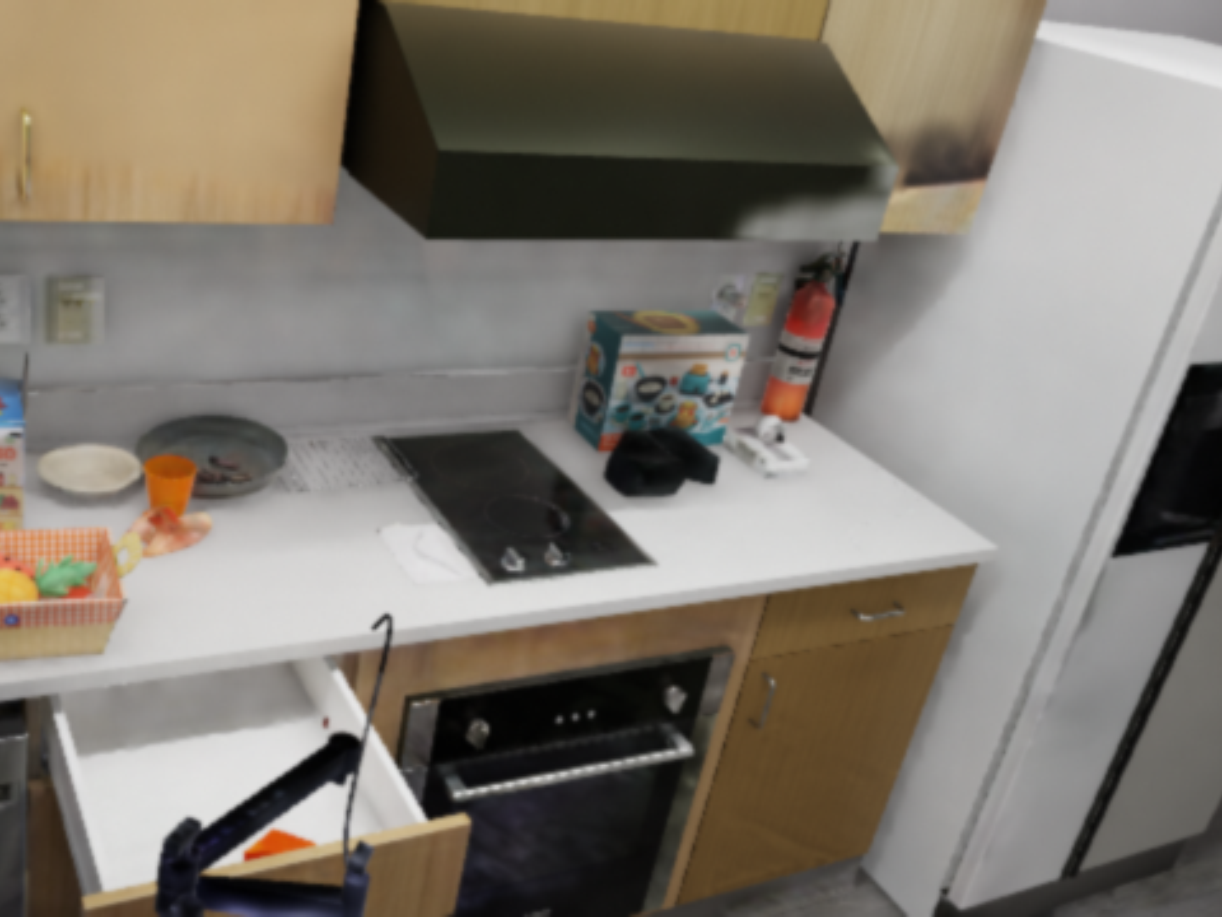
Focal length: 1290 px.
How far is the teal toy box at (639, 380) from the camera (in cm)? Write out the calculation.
Physical span ≈ 31.5 cm
Endpoints: (575, 380), (737, 380)
Span in pixels = 737 - 575 = 162 px
Distance = focal length · physical span / span in pixels = 1290 · 31.5 / 162 = 250.8 cm
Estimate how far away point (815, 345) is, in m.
2.63
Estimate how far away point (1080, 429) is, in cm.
223.2
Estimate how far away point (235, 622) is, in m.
1.77
